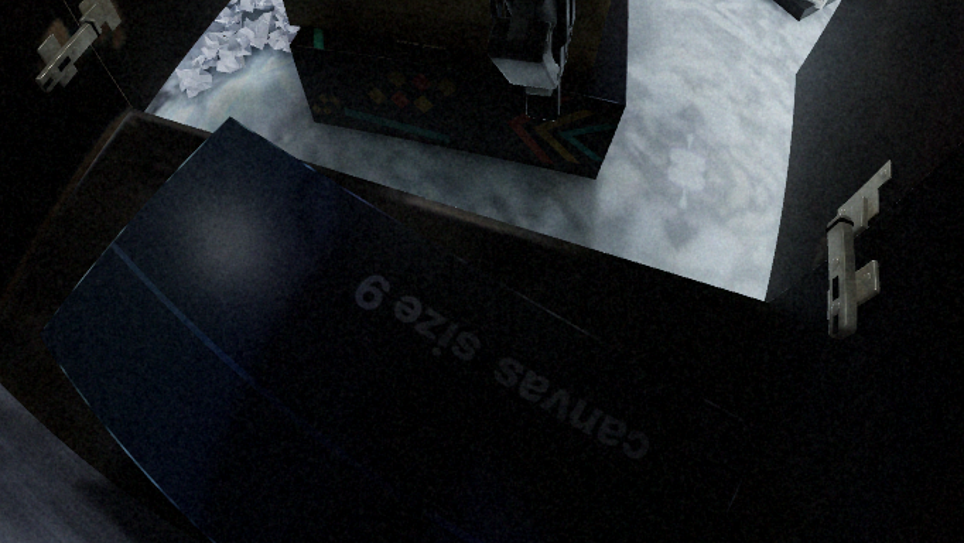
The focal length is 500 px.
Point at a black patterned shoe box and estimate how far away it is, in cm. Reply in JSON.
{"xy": [567, 140], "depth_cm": 45.3}
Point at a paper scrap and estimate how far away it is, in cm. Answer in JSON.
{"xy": [226, 53], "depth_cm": 58.5}
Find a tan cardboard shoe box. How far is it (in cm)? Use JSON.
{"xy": [434, 14], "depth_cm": 39.8}
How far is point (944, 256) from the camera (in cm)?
14.9
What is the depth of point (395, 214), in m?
0.366
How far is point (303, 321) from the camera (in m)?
0.202
